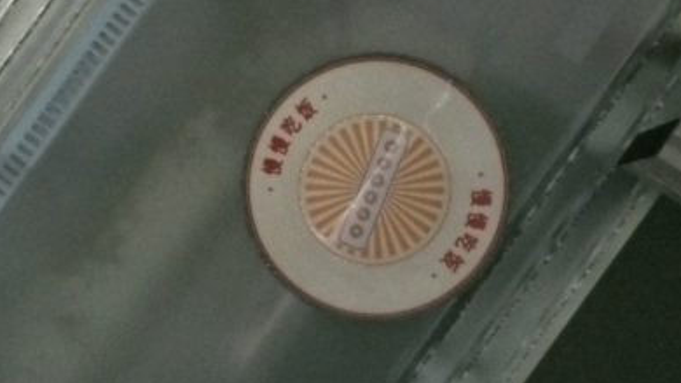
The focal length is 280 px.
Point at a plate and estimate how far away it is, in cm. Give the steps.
Pixel: (372, 153)
Opposite edges: (241, 187), (513, 187)
Span in the image = 513 - 241 = 272 px
True span ≈ 19.8 cm
Distance = focal length × true span / span in the image = 280 × 19.8 / 272 = 20.4 cm
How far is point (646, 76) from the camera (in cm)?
22.8
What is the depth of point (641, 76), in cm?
22.8
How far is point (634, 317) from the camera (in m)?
0.947
